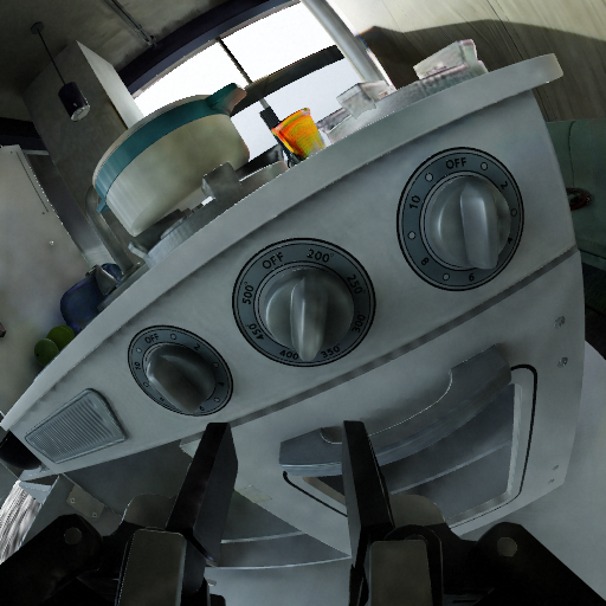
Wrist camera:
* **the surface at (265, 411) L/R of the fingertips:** Left
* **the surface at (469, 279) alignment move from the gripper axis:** 0.07 metres right; 0.04 metres up
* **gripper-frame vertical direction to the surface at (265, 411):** Down
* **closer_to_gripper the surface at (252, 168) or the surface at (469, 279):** The surface at (469, 279)
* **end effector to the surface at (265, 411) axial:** 0.06 metres
